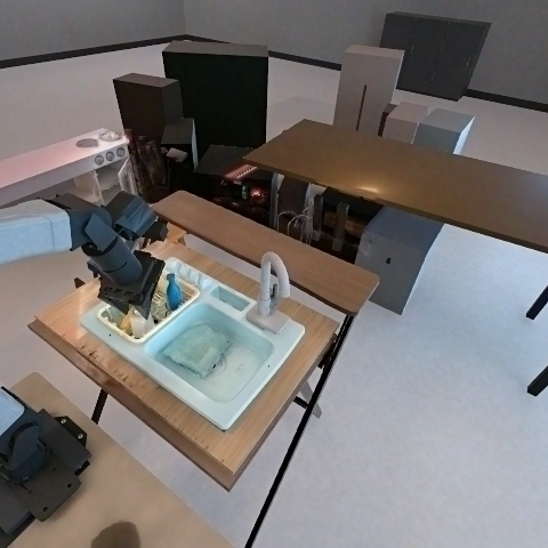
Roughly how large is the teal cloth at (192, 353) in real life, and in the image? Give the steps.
True size ≈ 10.0 cm
Edges: (180, 366), (214, 332)
Size in pixels = √((214 − 180)² + (366 − 332)²) = 48 px
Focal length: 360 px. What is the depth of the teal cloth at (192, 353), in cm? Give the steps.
Depth = focal length × true size / size in pixels = 360 × 10.0 / 48 = 75.0 cm
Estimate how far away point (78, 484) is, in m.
0.579
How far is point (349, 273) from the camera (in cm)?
85.4
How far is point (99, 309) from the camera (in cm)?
73.4
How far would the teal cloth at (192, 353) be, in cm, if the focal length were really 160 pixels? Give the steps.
Depth = focal length × true size / size in pixels = 160 × 10.0 / 48 = 33.3 cm
